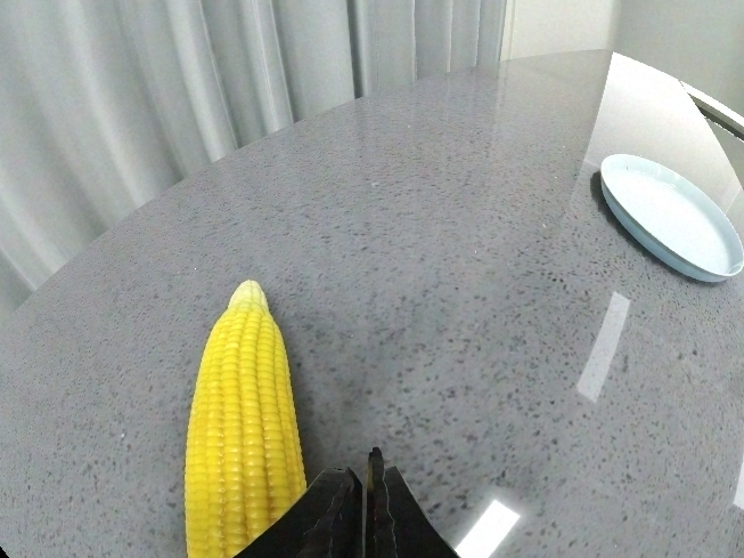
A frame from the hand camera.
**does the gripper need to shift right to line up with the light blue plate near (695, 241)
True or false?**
True

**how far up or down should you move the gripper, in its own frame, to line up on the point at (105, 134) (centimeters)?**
You'd move 18.4 centimeters up.

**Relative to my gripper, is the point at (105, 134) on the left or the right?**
The answer is left.

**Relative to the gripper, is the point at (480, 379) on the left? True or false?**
False

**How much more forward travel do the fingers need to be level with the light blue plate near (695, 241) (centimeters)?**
12.9 centimeters ahead.

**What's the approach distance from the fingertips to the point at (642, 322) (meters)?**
About 0.092 meters.

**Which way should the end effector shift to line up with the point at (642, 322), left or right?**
Right, as far as I can tell.

